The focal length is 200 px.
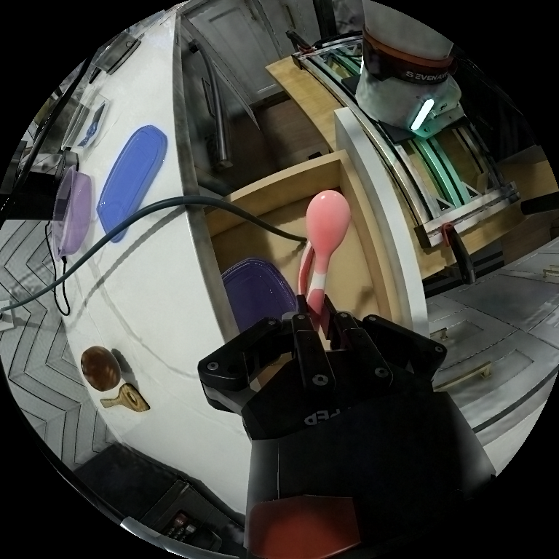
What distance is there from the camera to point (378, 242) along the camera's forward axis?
214 mm

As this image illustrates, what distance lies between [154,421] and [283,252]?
0.376 metres

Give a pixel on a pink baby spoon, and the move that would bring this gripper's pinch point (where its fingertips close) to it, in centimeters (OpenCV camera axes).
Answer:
(324, 231), offset (-0.2, -4.8, -6.3)

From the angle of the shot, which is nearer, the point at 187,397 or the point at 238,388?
the point at 238,388

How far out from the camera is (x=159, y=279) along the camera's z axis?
185 millimetres

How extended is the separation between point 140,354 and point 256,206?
279mm

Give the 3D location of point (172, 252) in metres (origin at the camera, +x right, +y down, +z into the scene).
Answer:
(-0.103, -0.026, 0.176)

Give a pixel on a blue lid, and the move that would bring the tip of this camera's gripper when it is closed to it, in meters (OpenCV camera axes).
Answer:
(129, 193), offset (-0.216, -0.130, 0.020)

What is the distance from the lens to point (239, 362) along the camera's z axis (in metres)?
0.083

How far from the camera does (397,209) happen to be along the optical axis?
0.539 feet

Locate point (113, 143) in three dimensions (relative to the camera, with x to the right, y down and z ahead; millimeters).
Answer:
(-284, -232, 205)

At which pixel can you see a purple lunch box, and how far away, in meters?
(65,231), 0.249 meters

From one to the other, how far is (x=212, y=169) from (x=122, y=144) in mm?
163

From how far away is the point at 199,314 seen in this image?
6.86 inches

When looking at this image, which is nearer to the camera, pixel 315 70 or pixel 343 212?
pixel 343 212

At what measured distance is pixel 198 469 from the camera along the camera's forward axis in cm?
22.9

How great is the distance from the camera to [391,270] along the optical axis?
212 millimetres

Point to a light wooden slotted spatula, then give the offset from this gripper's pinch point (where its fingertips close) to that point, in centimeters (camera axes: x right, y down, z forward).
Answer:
[123, 398], offset (-31.4, 19.7, 7.9)

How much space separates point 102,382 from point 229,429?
0.183 meters

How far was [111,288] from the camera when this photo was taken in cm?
21.9
